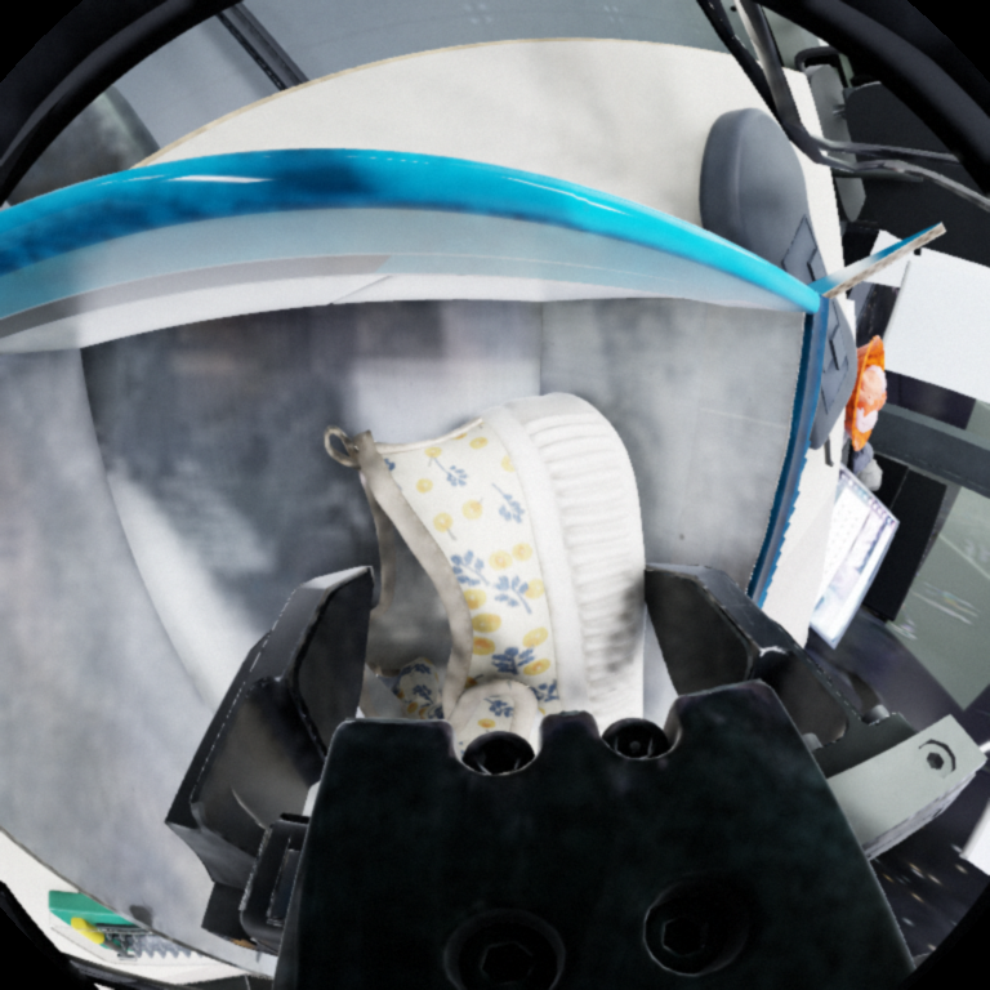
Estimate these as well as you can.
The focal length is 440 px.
Measure how far the spot at pixel (361, 75) is from the gripper's fingertips. In inches, please. A rough figure will do.
approx. 6 inches
Give the horizontal offset in the image from the fingertips to the spot at pixel (248, 507). In inches, please. A rough figure will do.
3 inches to the left
Identify whether the end effector should move up or down in the wrist image to point at the spot at pixel (248, 507).
up
Give the two-axis move, ignoring depth, that centers the gripper on the spot at pixel (378, 63). In inches, please. A rough figure will do.
1 inch to the left; 6 inches up
